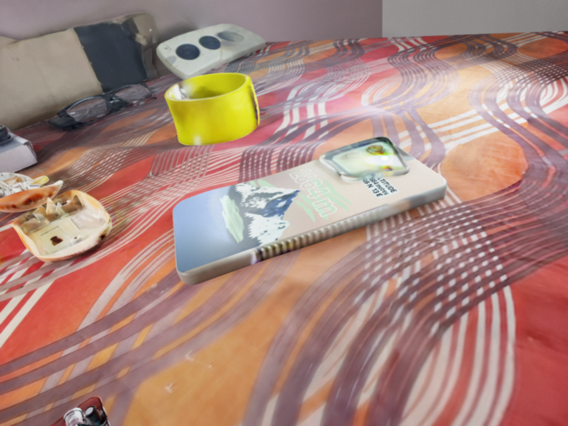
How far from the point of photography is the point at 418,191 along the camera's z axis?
20.5 cm

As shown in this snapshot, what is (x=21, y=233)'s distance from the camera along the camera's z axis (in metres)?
0.234

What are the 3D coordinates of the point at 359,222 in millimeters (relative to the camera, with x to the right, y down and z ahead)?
(44, 6, 197)

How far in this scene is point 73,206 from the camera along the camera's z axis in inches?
10.68

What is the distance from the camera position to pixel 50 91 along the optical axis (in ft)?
1.777

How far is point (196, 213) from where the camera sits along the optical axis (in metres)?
0.223

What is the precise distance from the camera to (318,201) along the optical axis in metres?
0.211

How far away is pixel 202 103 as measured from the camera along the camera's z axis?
0.321m

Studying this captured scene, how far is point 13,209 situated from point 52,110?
14.13 inches

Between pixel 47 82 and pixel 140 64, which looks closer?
pixel 47 82

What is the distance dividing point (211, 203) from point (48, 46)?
514 millimetres

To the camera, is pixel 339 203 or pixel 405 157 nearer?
pixel 339 203

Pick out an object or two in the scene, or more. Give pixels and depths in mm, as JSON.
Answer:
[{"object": "phone", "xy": [319, 215], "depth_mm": 201}, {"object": "yellow ring", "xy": [212, 121], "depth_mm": 332}, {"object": "eyeglasses", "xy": [96, 102], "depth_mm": 498}, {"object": "white rounded block", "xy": [196, 52], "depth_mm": 632}]

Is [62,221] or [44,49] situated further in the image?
[44,49]

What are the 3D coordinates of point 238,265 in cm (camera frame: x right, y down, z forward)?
(-2.5, 2.9, 18.5)

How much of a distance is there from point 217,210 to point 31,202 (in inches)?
6.46

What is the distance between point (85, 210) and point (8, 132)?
218 mm

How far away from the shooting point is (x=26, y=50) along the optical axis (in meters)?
0.517
